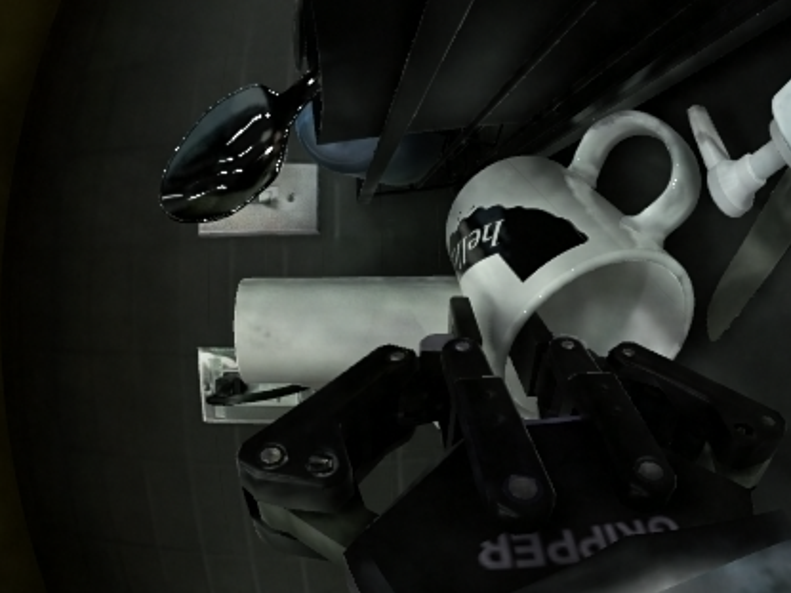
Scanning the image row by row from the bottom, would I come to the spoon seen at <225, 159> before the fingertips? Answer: No.
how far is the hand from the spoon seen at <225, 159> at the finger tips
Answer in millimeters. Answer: 132 millimeters.
